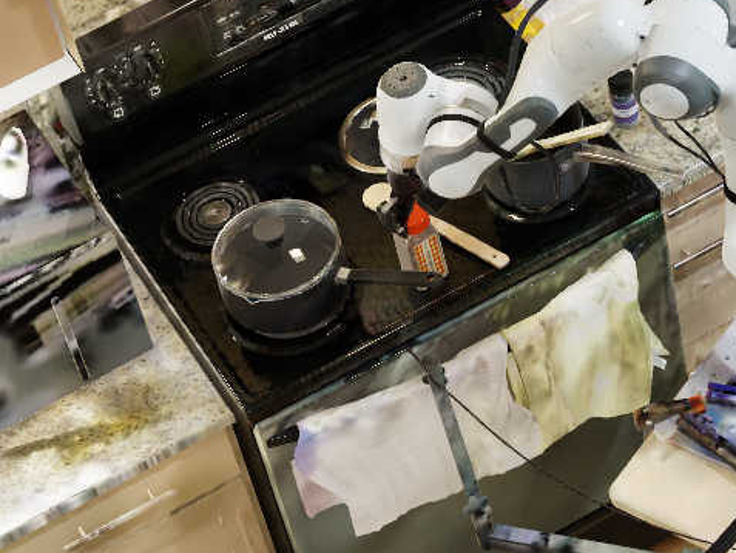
Work out how far the wooden cooking utensil at (480, 249) is from the camera's viewpoint. [feet] A rough figure will do. Write numbers in words.
Answer:
Fifteen feet
How long would a straight line from point (610, 527) to point (147, 373) be in feet? A rough figure will do. Write numbers in words.
Answer:
Three feet
How far off is point (147, 373) from whoever took this picture in feet? A rough figure will do. Write numbers in words.
Answer:
Fifteen feet
Distance of the small black pot at (250, 315) from the lens in feet? A rough figure will do. Write numbers in words.
Answer:
Fifteen feet
Give me the depth of the towel at (574, 373). [feet] A rough figure will do. Write numbers in words.
Answer:
Fifteen feet
Depth of point (699, 386) from the viewer in feet? A rough figure will do. Write numbers in words.
Answer:
Fourteen feet
Point (142, 150) is how far from the camera in feet? A rough figure will do. Write numbers in words.
Answer:
Sixteen feet
Can you estimate how far the wooden cooking utensil at (480, 249) is from point (84, 348) in feet? A rough figure will do. Write numbers in words.
Answer:
Two feet
